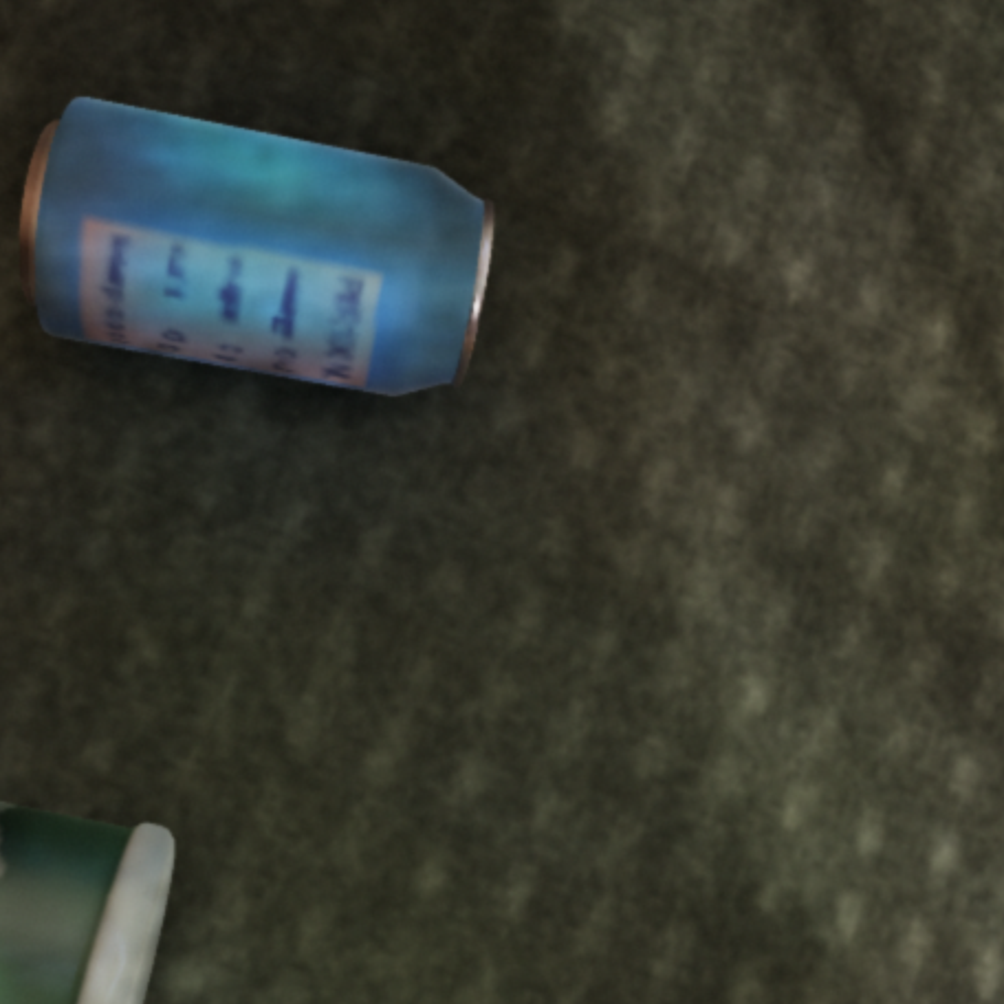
> open gripper how much for the blue can? Roughly is fine.
6 cm.
> What's the biggest dimension of the blue can? Roughly is fine.
12 cm.
